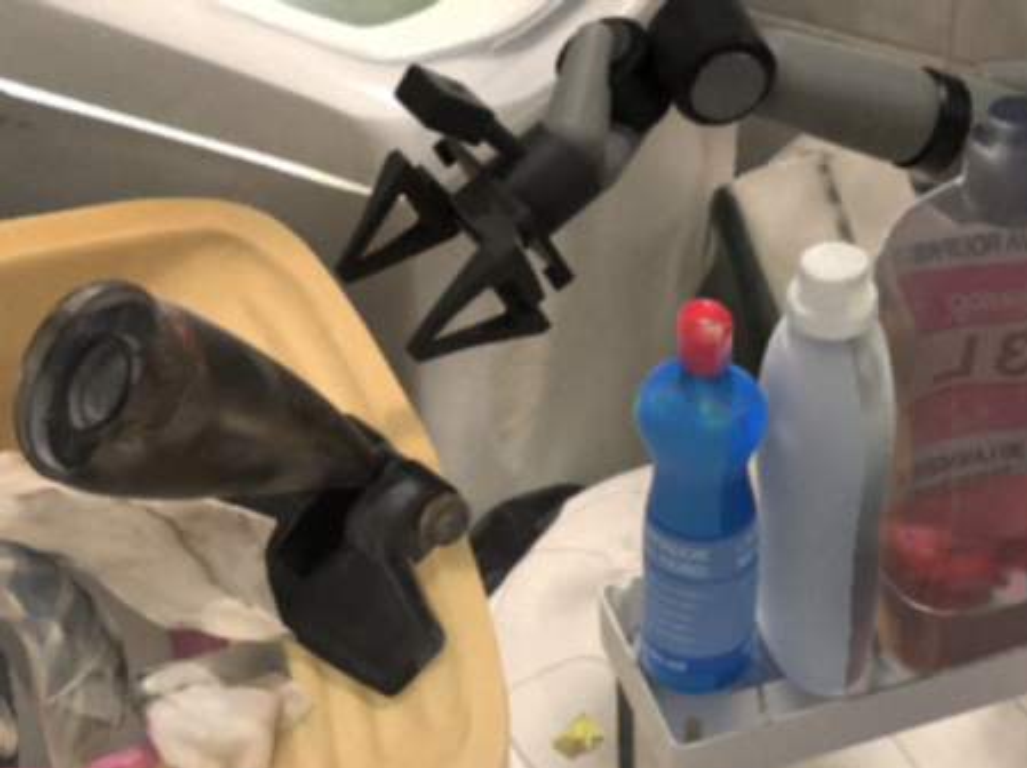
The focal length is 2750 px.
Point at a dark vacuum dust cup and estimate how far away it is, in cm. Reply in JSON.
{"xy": [353, 593], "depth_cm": 158.5}
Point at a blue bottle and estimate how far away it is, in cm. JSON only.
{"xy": [712, 549], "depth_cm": 141.1}
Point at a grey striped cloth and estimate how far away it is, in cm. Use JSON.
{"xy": [67, 620], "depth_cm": 149.4}
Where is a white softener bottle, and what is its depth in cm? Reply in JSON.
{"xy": [808, 440], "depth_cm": 137.1}
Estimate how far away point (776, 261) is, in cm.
231.3
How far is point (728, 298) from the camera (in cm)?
230.3
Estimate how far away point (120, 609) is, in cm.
157.2
